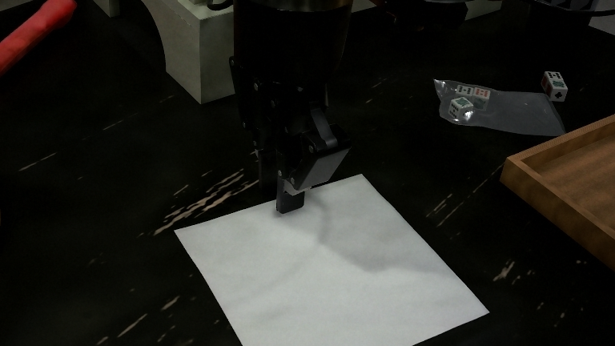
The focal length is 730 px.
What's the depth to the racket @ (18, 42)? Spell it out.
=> six hundred ninety millimetres
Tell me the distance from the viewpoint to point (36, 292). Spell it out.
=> four hundred eighty-nine millimetres
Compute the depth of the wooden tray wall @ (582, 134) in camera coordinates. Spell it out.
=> six hundred forty-six millimetres
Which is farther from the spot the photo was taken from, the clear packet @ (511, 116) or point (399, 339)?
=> the clear packet @ (511, 116)
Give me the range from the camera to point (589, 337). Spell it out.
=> four hundred ninety-eight millimetres
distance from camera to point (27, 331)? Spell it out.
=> four hundred sixty-four millimetres
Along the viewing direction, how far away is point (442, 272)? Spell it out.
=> five hundred thirty-one millimetres
